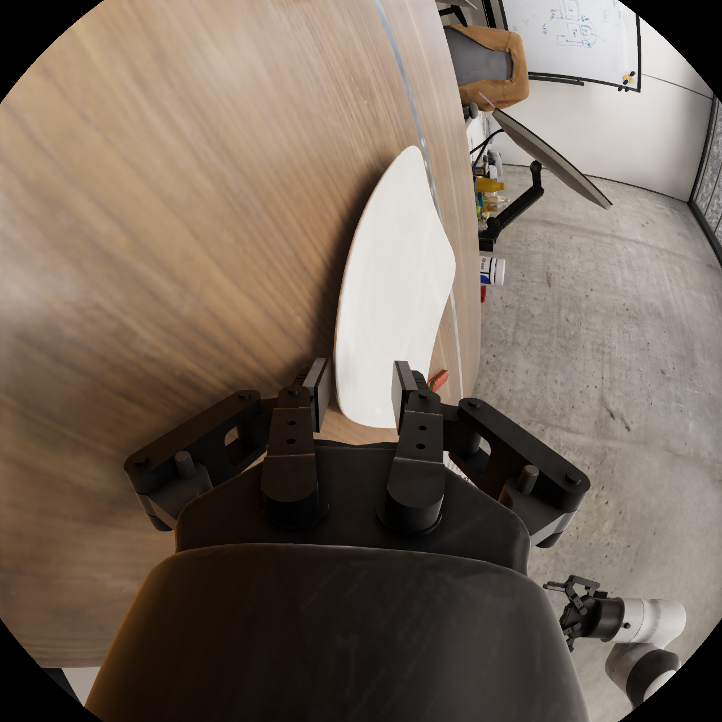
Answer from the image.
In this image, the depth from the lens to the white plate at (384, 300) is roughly 235 millimeters.
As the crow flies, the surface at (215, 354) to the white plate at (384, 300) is 150 millimeters.
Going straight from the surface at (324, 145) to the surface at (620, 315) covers 1463 millimeters.
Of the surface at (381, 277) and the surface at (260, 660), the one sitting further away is the surface at (381, 277).
